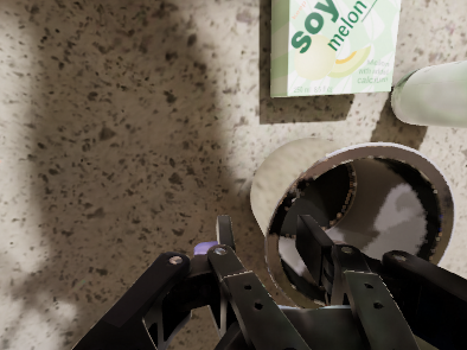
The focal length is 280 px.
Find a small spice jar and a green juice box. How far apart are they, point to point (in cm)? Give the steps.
Small spice jar: pixel (461, 101), depth: about 15.7 cm
Green juice box: pixel (356, 20), depth: about 16.3 cm
Gap in the image plane: about 7.3 cm
Depth gap = 16.3 - 15.7 = 0.6 cm
Total distance = sqrt(gap in the image plane^2 + depth gap^2) = sqrt(7.3^2 + 0.6^2) = 7.3 cm
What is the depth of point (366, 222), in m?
0.206
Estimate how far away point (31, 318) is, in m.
0.239
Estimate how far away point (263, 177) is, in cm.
19.7
